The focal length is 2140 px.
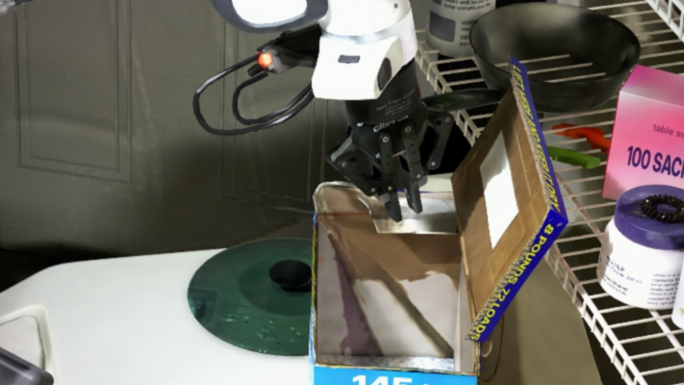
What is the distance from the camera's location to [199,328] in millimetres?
2525

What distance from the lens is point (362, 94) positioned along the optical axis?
196.5cm

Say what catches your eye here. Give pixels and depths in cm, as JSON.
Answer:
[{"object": "hair tie", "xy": [681, 209], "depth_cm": 202.7}, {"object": "green plastic bar", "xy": [568, 158], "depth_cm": 228.3}, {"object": "orange plastic bar", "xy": [594, 141], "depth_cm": 231.8}]

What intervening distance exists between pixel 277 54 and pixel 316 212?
0.273 m

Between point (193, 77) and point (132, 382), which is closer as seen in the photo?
point (132, 382)

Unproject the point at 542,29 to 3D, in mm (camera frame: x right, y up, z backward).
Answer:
(233, 190, -2499)

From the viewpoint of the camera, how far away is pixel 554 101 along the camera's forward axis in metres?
2.358

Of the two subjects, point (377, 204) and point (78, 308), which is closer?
point (377, 204)

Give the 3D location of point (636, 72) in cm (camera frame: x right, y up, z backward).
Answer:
(30.2, 12.3, -219.6)

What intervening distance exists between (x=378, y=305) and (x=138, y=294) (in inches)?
13.92

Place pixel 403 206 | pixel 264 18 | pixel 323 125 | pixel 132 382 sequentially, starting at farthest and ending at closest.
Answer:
1. pixel 323 125
2. pixel 132 382
3. pixel 403 206
4. pixel 264 18

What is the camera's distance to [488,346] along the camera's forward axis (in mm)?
2381

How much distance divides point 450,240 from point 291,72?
65.13 inches

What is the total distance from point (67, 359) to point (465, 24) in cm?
59.7

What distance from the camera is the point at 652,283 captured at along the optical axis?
203.3 centimetres

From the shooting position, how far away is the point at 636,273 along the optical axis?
2034 mm

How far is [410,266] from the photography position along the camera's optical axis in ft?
7.678

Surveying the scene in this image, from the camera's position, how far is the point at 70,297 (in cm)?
256.9
